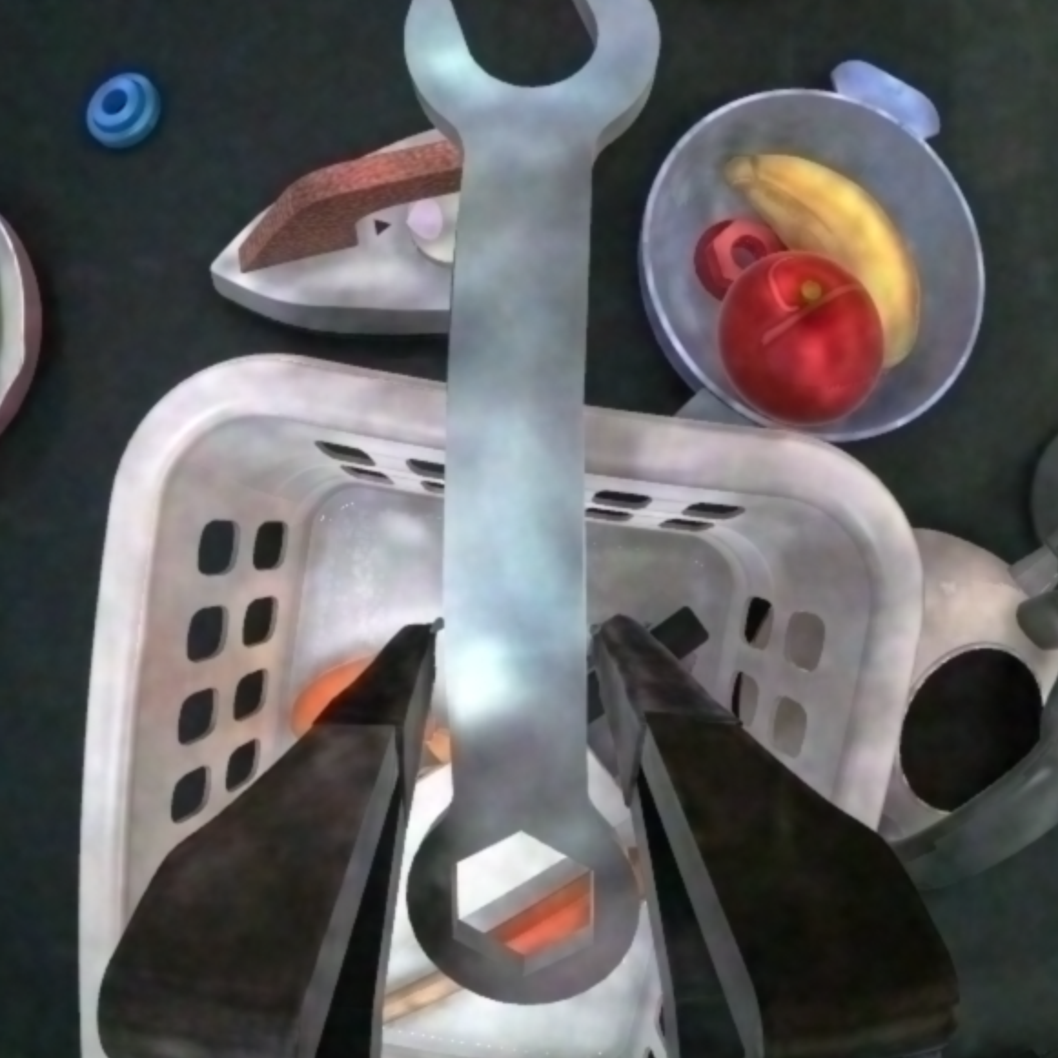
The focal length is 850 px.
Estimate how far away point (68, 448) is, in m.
0.304
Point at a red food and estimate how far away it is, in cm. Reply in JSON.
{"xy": [814, 332], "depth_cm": 24.1}
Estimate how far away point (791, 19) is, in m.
0.320
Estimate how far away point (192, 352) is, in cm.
30.8
